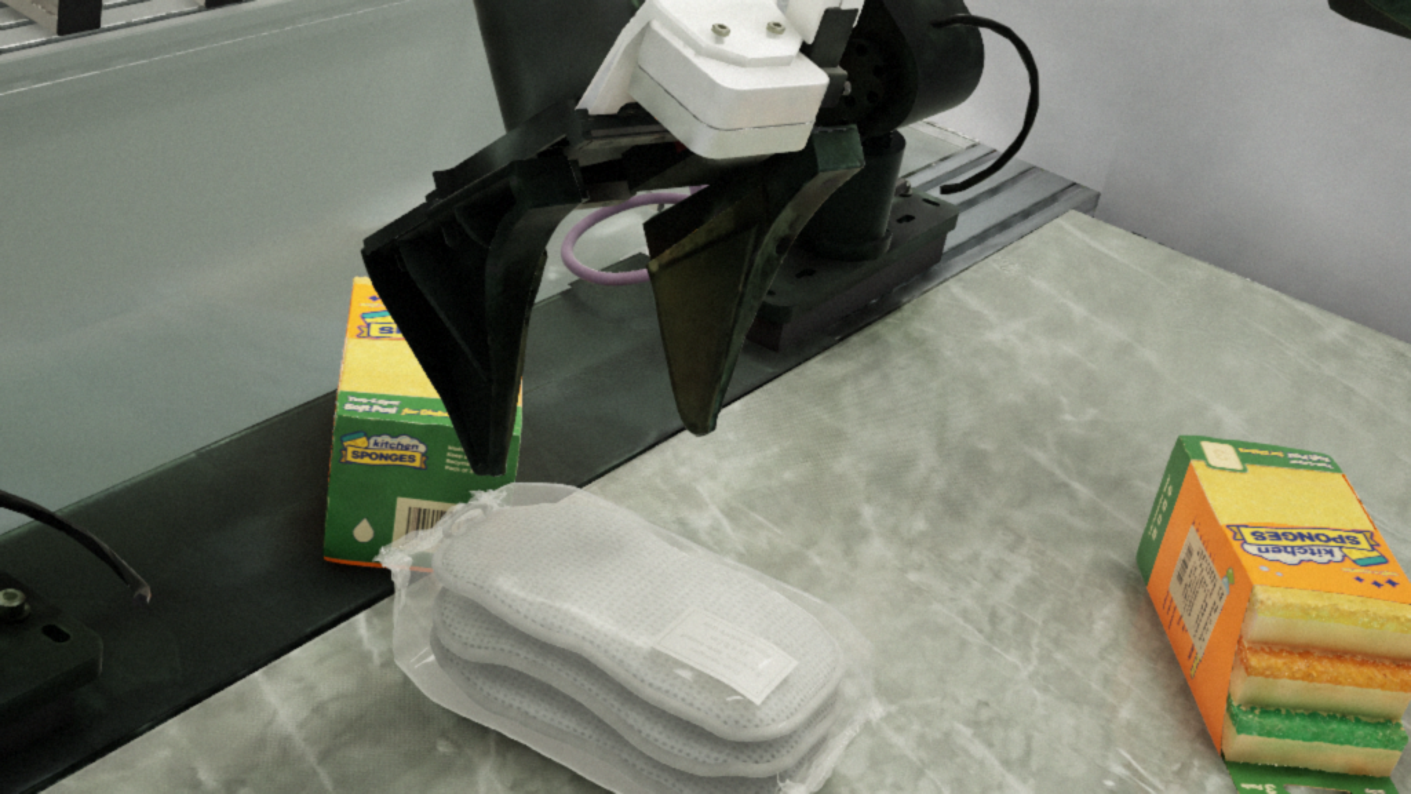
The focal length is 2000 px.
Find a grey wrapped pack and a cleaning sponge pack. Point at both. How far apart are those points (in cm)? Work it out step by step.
Grey wrapped pack: pixel (685, 694), depth ≈ 65.3 cm
Cleaning sponge pack: pixel (1284, 667), depth ≈ 75.7 cm
Difference in the image plane ≈ 22.6 cm
Depth difference = 75.7 − 65.3 = 10.4 cm
Distance = √(difference in the image plane² + depth difference²) = √(22.6² + 10.4²) = 24.9 cm
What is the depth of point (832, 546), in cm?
85.2
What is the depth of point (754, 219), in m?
0.67
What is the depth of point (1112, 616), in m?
0.84
